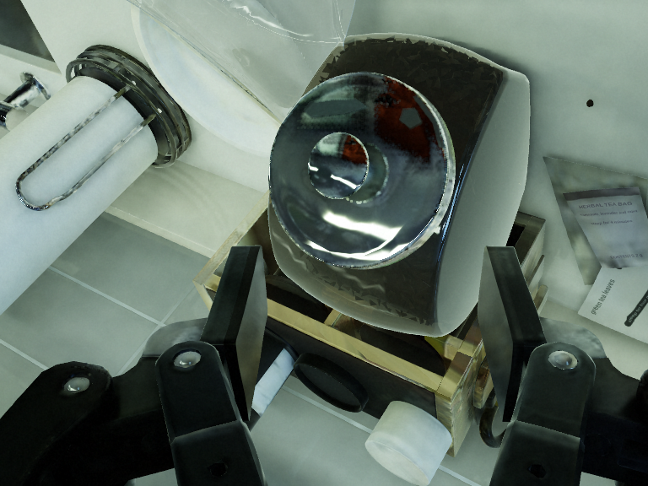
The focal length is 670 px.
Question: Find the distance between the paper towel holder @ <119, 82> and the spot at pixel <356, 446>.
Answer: 48.4 cm.

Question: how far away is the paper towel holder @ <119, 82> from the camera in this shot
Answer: 78.7 cm.

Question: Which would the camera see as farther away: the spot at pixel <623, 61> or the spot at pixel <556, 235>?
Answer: The spot at pixel <556, 235>.

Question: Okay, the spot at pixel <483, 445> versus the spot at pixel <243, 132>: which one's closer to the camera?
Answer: The spot at pixel <483, 445>.

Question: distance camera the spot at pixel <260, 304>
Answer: 16.0 cm.

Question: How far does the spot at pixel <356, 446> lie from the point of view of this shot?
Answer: 65.0 cm.

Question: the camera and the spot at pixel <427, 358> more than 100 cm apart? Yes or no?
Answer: No.

